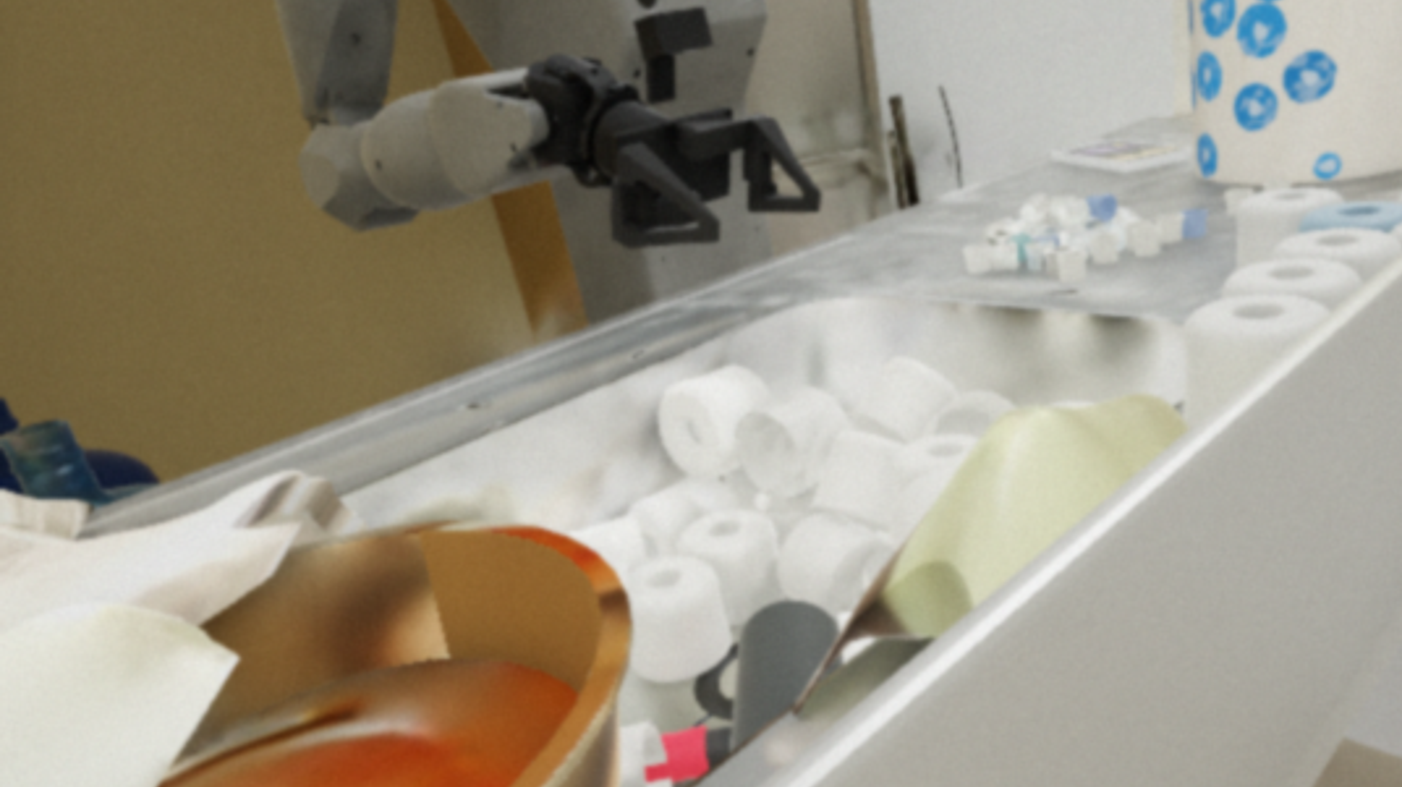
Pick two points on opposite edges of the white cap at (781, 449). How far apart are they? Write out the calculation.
Real size ≈ 7.4 cm
Opposite edges: (742, 470), (845, 415)
Size in the image = √((845 − 742)² + (470 − 415)²) = 117 px
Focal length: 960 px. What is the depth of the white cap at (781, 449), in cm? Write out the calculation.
Depth = focal length × real size ÷ size in the image = 960 × 7.4 ÷ 117 = 60.7 cm
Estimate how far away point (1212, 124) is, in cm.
83.5
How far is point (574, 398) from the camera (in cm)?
59.0
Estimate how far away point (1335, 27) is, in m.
0.736
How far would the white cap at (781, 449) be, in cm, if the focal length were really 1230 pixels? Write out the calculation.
Depth = focal length × real size ÷ size in the image = 1230 × 7.4 ÷ 117 = 77.8 cm
